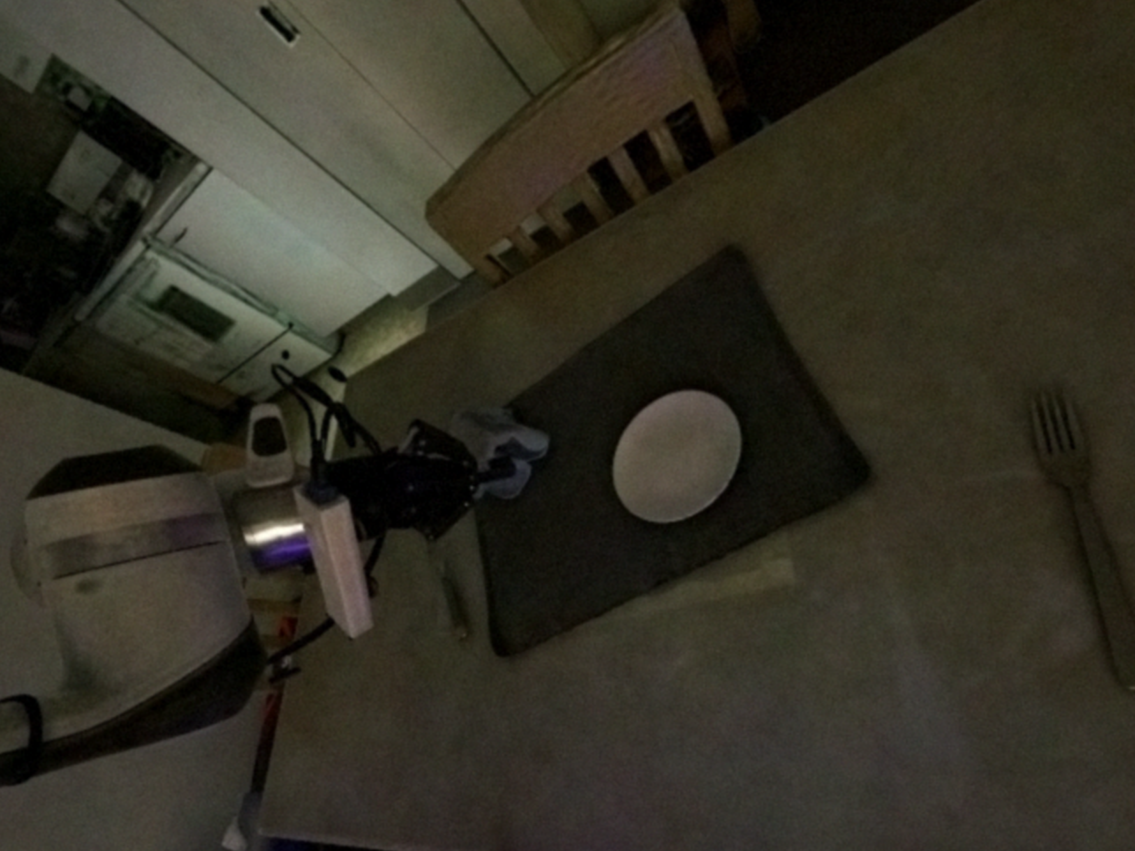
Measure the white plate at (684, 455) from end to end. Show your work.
Real size ≈ 13.9 cm
Edges: (626, 507), (727, 406)
Apparent size = √((727 − 626)² + (507 − 406)²) = 143 px
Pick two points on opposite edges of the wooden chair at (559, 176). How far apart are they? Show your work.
Real size ≈ 41.3 cm
Edges: (458, 253), (705, 67)
Apparent size = √((705 − 458)² + (253 − 67)²) = 309 px
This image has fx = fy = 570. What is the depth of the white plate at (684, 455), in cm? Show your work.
Distance from the camera = focal length × real size / apparent size = 570 × 13.9 / 143 = 55.4 cm
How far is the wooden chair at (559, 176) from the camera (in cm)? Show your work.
Distance from the camera = focal length × real size / apparent size = 570 × 41.3 / 309 = 76.2 cm
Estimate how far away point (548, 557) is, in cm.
63.9
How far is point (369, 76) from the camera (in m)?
1.744
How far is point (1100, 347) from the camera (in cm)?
40.5
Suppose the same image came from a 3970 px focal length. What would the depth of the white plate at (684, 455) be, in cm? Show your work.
Distance from the camera = focal length × real size / apparent size = 3970 × 13.9 / 143 = 385.9 cm
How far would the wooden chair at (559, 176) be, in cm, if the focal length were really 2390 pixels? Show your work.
Distance from the camera = focal length × real size / apparent size = 2390 × 41.3 / 309 = 319.4 cm
